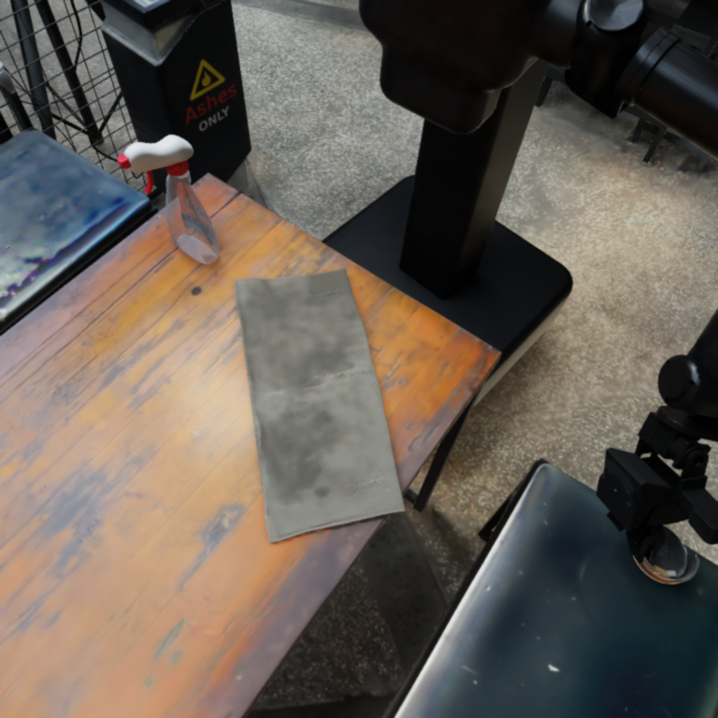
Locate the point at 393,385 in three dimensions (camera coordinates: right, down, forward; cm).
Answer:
(5.0, 3.9, 90.6)

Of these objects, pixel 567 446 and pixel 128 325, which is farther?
pixel 567 446

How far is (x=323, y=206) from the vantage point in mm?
2069

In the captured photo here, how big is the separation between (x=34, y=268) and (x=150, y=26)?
571 millimetres

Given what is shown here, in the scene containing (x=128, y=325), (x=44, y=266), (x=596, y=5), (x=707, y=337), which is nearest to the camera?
(x=596, y=5)

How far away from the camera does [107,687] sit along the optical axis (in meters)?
0.688

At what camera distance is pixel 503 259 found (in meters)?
1.632

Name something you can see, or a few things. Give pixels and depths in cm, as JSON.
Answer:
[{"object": "grey cloth", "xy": [343, 421], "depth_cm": 86.6}, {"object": "clear spray bottle", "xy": [190, 221], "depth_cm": 92.1}]

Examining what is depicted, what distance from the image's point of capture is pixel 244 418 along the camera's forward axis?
866mm

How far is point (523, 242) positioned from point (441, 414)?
0.932 metres

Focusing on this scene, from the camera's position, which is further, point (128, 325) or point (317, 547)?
point (128, 325)

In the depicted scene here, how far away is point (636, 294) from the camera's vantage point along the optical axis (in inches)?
76.90

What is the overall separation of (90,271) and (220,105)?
0.813 meters

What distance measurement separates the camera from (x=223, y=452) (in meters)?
0.838

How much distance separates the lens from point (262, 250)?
3.359 feet

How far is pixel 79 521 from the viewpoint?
0.780 meters

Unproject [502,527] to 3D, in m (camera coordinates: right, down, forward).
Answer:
(0.251, 0.295, 1.079)

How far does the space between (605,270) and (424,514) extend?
40.59 inches
